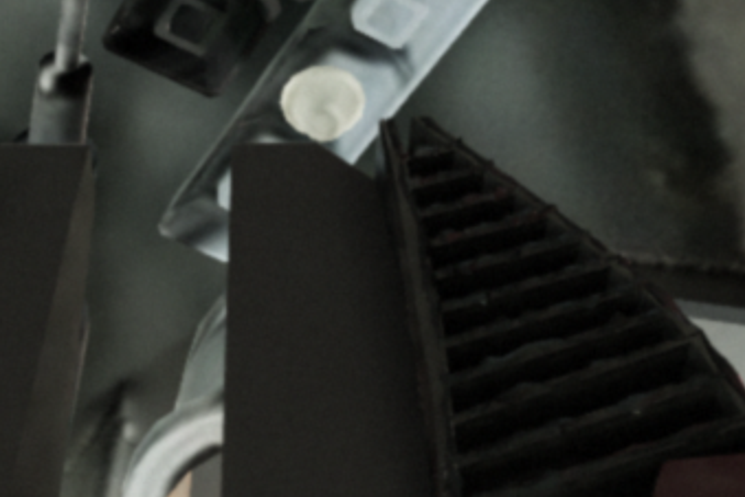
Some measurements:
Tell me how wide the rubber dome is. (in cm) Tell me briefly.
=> 1.0 cm
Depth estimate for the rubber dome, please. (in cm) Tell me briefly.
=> About 14.9 cm from the camera.
